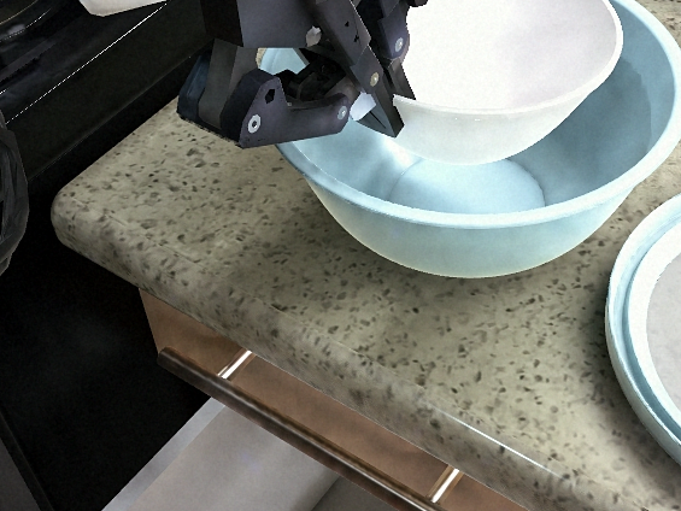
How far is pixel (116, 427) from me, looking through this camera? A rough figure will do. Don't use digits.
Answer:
Sixty-six centimetres
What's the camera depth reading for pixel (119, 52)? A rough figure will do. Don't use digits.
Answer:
Fifty-two centimetres
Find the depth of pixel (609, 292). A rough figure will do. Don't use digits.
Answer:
Forty-four centimetres
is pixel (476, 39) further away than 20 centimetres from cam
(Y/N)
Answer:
Y
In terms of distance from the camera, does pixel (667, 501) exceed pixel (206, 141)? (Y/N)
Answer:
N
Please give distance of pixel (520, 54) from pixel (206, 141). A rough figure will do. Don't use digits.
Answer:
Seventeen centimetres
